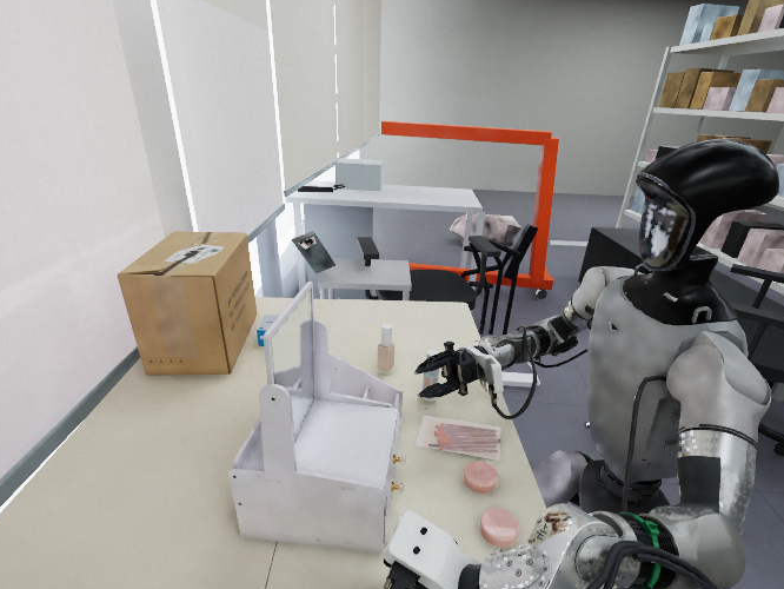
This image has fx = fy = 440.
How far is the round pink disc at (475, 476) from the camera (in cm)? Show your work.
Actual size ~ 5.4 cm
Edge pixels: (462, 473), (497, 481)
Size in the image = sqrt((497 - 462)**2 + (481 - 473)**2) = 36 px
Distance from the camera = focal length * actual size / size in the image = 440 * 5.4 / 36 = 66.0 cm
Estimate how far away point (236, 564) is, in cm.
55.3
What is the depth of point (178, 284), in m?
0.81
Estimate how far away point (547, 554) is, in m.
0.34
